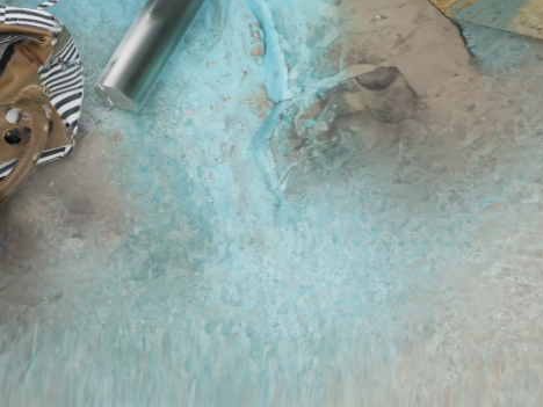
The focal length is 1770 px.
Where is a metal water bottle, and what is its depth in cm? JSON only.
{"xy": [159, 12], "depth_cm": 238.3}
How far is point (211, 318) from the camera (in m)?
2.317
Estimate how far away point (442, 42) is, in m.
2.464
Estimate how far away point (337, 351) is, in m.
2.283
